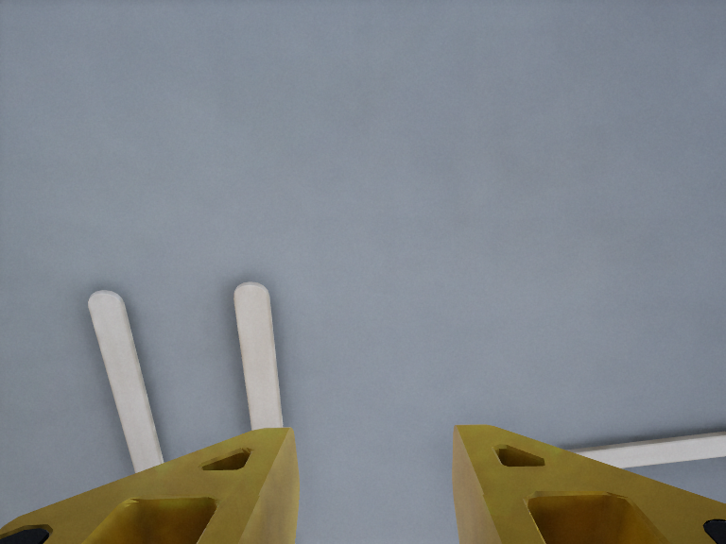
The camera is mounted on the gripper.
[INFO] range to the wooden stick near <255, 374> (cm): 13.0
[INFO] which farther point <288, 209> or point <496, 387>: point <496, 387>
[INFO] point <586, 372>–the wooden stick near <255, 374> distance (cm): 6.5
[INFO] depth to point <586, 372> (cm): 13.1
